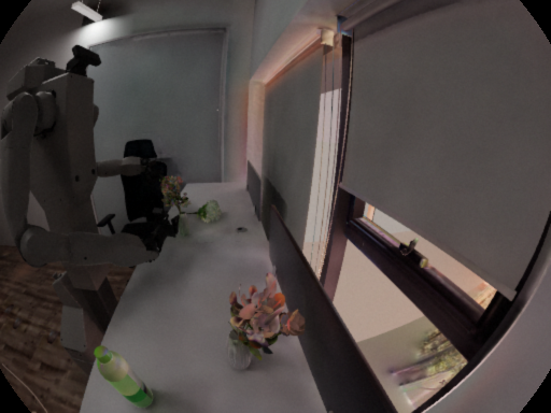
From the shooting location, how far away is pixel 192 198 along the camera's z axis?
163.9 cm

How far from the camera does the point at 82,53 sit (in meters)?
0.409

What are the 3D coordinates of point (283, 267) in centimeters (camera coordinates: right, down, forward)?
(2.5, 18.8, 66.5)

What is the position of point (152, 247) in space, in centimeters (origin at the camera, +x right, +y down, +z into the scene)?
(-44.3, 14.9, 69.8)

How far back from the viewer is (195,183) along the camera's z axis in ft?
6.787

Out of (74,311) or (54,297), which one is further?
(54,297)

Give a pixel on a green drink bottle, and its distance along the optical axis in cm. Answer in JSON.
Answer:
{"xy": [111, 371], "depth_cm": 22.7}

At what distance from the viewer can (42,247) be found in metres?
0.346

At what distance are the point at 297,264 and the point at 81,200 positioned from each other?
863mm

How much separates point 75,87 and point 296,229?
3.918ft

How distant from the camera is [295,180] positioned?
3.803 ft

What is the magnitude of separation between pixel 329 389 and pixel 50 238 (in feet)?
2.550

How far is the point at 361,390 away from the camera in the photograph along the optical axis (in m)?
0.219

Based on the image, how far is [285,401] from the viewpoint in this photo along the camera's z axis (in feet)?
1.181

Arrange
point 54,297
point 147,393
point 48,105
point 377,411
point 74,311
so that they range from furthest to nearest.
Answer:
point 54,297
point 74,311
point 48,105
point 147,393
point 377,411

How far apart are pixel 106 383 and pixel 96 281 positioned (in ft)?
1.836

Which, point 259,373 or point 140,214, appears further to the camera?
point 140,214

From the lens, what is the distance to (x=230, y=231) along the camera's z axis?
115.6 centimetres
